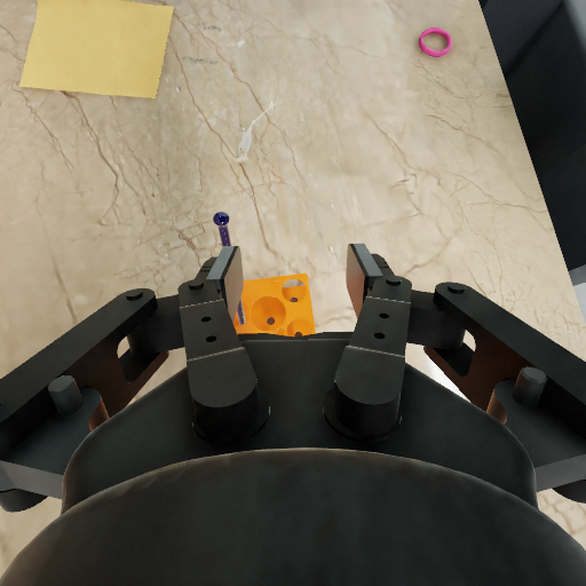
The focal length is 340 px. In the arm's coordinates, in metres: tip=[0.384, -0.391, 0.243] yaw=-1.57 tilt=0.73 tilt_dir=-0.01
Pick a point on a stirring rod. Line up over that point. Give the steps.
Stirring rod: pixel (221, 218)
Spot straight below the gripper: (293, 326)
Offset right in the image: about -0.043 m
Offset up in the image: about 0.046 m
Image right, in the arm's axes = (cos(yaw), sin(yaw)) = (cos(-1.57), sin(-1.57)) = (0.001, -1.000)
Image up, in the arm's axes = (-sin(yaw), cos(yaw)) = (1.000, 0.001)
Move = offset right * image right + offset up * image up = -0.043 * (0.001, -1.000) + 0.046 * (1.000, 0.001) = (0.046, 0.043) m
Target = tip + move = (0.384, -0.391) + (0.046, 0.043) = (0.430, -0.348) m
Length of the move = sqrt(0.046^2 + 0.043^2) = 0.063 m
Lined up before moving (within 0.02 m)? 0.063 >= 0.02, so no
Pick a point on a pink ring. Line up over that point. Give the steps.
Pink ring: pixel (426, 49)
Spot straight below the gripper: (293, 326)
Offset right in the image: about 0.169 m
Offset up in the image: about 0.339 m
Image right, in the arm's axes = (cos(yaw), sin(yaw)) = (cos(-1.57), sin(-1.57)) = (0.001, -1.000)
Image up, in the arm's axes = (-sin(yaw), cos(yaw)) = (1.000, 0.001)
Move = offset right * image right + offset up * image up = 0.169 * (0.001, -1.000) + 0.339 * (1.000, 0.001) = (0.339, -0.169) m
Target = tip + move = (0.384, -0.391) + (0.339, -0.169) = (0.723, -0.560) m
Length of the move = sqrt(0.339^2 + (-0.169)^2) = 0.379 m
Lined up before moving (within 0.02 m)? 0.379 >= 0.02, so no
